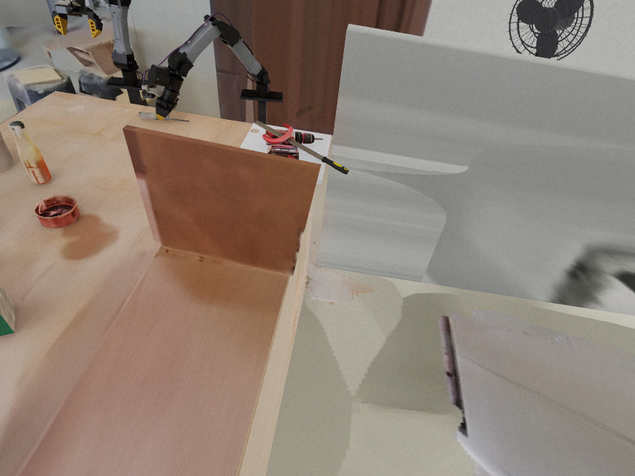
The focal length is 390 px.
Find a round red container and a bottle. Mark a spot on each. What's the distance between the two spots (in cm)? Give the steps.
Round red container: at (47, 208), depth ≈ 116.3 cm
Bottle: at (35, 155), depth ≈ 119.2 cm
Offset in the image plane ≈ 17.6 cm
Depth offset = 119.2 - 116.3 = 2.9 cm
Straight-line distance = √(offset in the image plane² + depth offset²) = √(17.6² + 2.9²) = 17.8 cm
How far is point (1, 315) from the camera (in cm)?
83.4
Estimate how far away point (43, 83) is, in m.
2.344
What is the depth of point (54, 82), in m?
2.389
